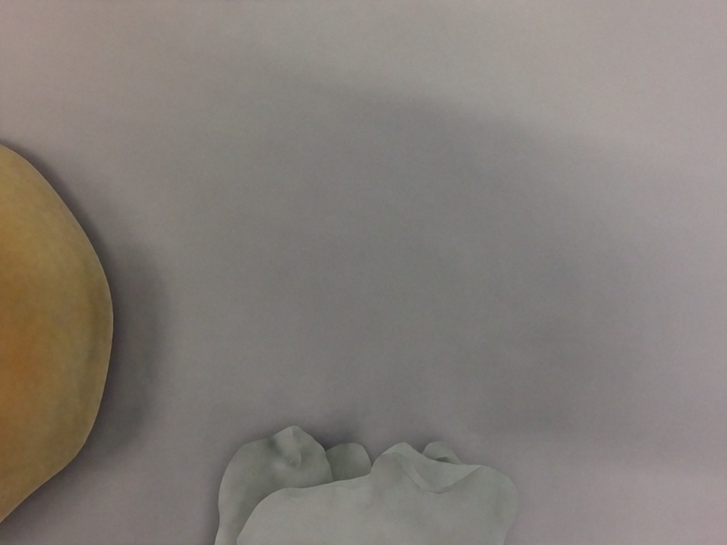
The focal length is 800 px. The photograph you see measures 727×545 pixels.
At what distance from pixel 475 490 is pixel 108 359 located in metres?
0.091

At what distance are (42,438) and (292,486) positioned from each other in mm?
56

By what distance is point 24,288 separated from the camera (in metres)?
0.178

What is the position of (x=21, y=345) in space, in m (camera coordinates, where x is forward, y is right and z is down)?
(0.176, -0.075, 0.016)

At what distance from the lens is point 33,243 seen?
0.594ft

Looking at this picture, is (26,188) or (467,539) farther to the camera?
(26,188)

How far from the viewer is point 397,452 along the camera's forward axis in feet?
0.520

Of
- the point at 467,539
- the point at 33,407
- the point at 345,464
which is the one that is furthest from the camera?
the point at 345,464

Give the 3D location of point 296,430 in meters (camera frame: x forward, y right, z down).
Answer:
(0.181, -0.015, 0.036)

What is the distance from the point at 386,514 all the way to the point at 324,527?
14 millimetres

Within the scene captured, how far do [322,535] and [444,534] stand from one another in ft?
0.086

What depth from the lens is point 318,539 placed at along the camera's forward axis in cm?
16.5

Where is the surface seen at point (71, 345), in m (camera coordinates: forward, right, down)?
(0.180, -0.066, 0.016)

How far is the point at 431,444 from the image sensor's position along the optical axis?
18.2 cm

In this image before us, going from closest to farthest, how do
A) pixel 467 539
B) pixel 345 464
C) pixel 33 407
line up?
pixel 467 539, pixel 33 407, pixel 345 464

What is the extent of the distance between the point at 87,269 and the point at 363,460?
0.081 m

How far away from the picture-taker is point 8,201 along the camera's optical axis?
0.183 m

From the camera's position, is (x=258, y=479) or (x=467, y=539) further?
(x=258, y=479)

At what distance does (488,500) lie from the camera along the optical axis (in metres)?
0.157

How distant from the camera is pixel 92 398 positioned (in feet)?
0.604

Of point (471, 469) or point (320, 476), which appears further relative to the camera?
point (320, 476)

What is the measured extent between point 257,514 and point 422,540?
37 millimetres

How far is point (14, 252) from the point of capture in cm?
17.9
